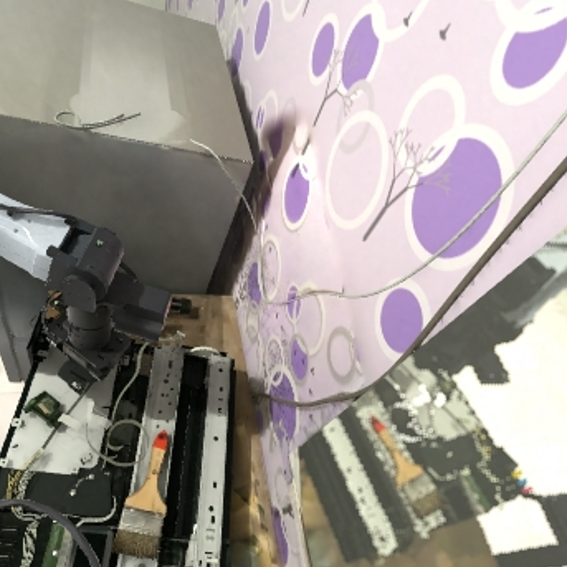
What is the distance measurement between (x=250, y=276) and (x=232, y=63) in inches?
22.28

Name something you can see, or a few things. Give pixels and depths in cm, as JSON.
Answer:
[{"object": "small green circuit board", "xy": [42, 409], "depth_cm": 63.7}, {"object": "wooden paint brush", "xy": [141, 533], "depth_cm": 58.7}]

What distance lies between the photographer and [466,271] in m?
0.391

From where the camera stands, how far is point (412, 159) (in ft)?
1.511

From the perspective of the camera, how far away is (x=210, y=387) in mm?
777

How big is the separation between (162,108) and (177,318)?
0.425 m

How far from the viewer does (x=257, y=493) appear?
2.519 feet

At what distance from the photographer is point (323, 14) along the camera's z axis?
0.651 m

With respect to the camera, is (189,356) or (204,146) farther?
(189,356)

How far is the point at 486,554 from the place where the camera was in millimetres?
348

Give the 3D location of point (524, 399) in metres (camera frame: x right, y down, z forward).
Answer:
(0.169, 0.083, 0.326)

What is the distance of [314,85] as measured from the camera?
0.667m

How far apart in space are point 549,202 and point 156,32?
87.4cm

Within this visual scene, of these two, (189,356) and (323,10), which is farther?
(189,356)

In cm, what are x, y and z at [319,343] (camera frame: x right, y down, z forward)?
(5.0, 8.7, 62.9)

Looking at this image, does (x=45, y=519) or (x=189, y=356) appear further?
(x=189, y=356)

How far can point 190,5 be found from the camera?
1684 millimetres

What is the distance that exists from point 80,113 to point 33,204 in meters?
0.187
